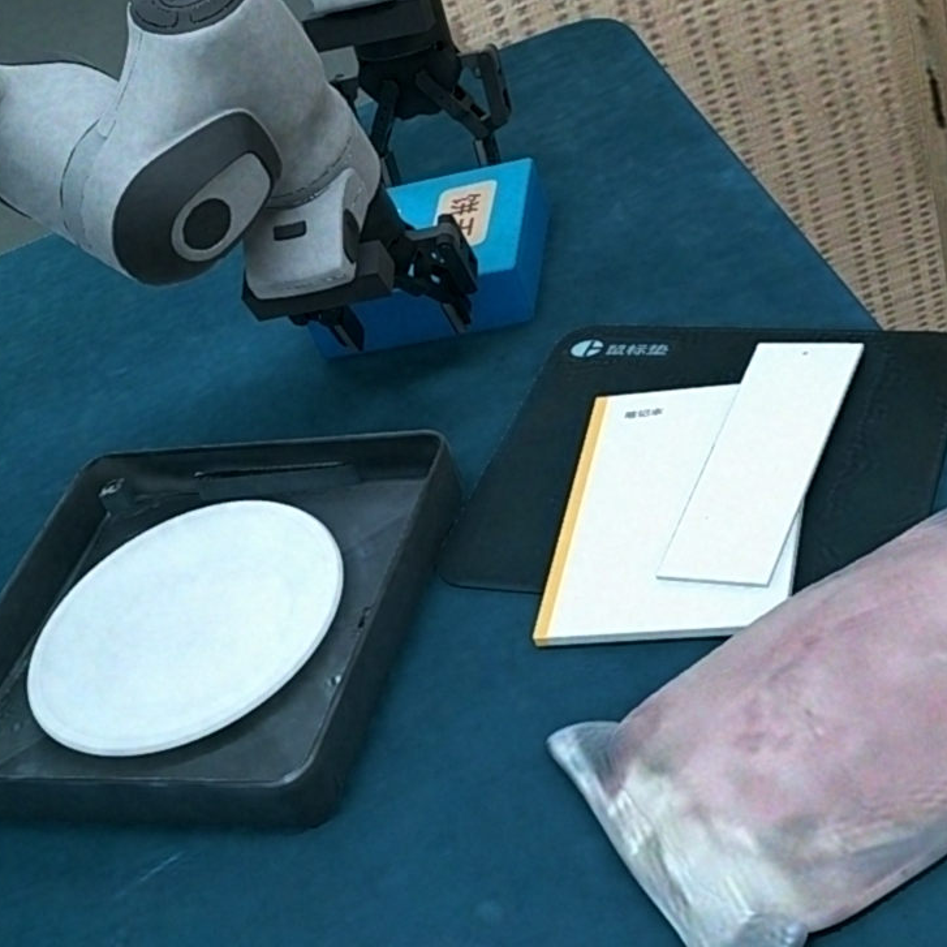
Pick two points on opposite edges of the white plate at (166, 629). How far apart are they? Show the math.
Physical span ≈ 20.6 cm
Edges: (40, 725), (329, 533)
Span in pixels = √((329 − 40)² + (725 − 533)²) = 347 px
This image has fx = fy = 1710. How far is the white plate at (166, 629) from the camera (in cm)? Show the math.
Depth = focal length × physical span / span in pixels = 1710 × 20.6 / 347 = 101.5 cm
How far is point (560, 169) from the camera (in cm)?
138.7
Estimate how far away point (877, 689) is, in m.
0.86
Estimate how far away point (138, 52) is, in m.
0.93
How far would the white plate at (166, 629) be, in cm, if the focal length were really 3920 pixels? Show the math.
Depth = focal length × physical span / span in pixels = 3920 × 20.6 / 347 = 232.7 cm
